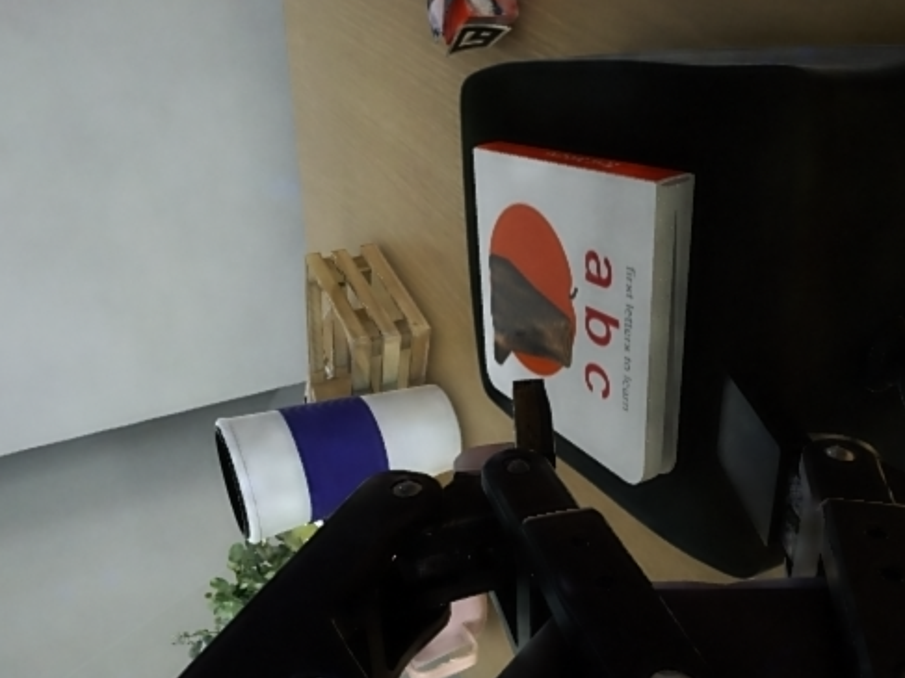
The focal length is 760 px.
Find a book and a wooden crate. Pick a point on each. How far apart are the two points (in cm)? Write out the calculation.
Book: pixel (590, 266), depth ≈ 22.0 cm
Wooden crate: pixel (376, 329), depth ≈ 54.7 cm
Offset across the image ≈ 11.3 cm
Depth offset = 54.7 − 22.0 = 32.7 cm
Distance = √(offset across the image² + depth offset²) = √(11.3² + 32.7²) = 34.6 cm
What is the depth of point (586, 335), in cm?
23.2
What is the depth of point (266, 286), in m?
0.93
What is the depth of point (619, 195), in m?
0.20
